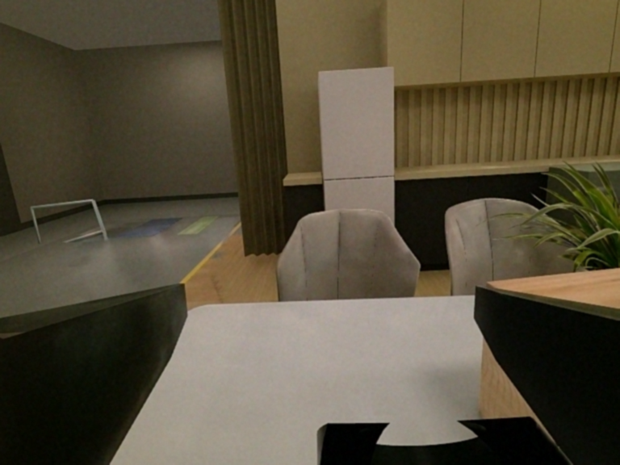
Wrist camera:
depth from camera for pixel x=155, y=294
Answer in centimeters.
Approx. 8.8 centimeters

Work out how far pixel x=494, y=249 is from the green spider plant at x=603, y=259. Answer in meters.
Approx. 0.424 meters

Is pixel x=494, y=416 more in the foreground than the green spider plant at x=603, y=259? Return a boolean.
True

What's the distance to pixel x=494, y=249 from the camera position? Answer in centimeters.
Approx. 114.4 centimeters

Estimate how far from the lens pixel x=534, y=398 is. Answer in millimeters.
Approx. 82 millimeters

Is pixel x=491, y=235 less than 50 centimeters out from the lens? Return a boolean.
False

